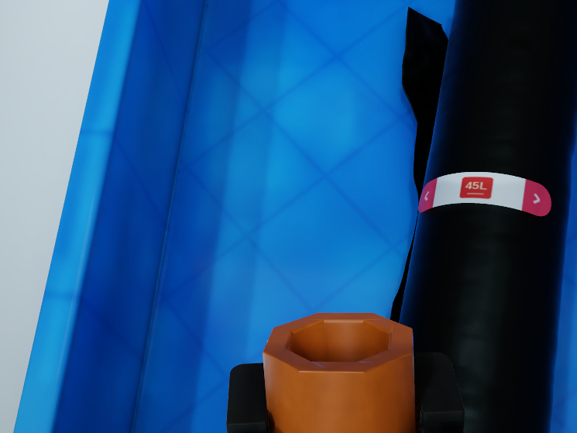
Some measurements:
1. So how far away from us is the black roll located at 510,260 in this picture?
23.2 centimeters
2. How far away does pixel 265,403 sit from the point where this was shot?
16.2 centimeters
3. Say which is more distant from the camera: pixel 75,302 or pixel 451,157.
Pixel 451,157
